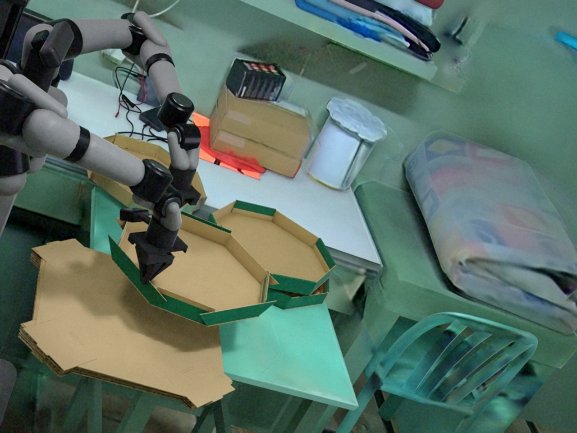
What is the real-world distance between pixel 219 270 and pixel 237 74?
95.2cm

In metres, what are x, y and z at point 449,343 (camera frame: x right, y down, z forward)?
(0.452, 0.356, 2.710)

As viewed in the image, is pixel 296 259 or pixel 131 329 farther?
pixel 296 259

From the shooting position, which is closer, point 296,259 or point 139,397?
point 139,397

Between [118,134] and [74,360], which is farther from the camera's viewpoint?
[118,134]

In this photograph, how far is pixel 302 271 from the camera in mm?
2409

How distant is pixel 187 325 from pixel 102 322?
199 mm

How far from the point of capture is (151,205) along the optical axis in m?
1.740

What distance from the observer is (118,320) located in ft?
6.315

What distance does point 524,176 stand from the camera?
3.078 metres

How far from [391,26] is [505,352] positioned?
981 mm

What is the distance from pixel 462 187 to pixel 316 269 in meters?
0.599

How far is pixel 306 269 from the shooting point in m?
2.430

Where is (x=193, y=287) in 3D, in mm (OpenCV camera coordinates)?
(-195, 145, 1980)

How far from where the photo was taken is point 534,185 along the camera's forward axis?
3054 mm

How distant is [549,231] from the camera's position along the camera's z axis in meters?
2.800

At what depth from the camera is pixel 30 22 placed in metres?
2.710

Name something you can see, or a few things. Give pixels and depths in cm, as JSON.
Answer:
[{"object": "black box", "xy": [240, 79], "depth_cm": 283.9}, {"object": "brown cardboard box", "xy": [254, 149], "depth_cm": 286.1}, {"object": "green chair", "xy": [419, 354], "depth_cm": 303.2}]
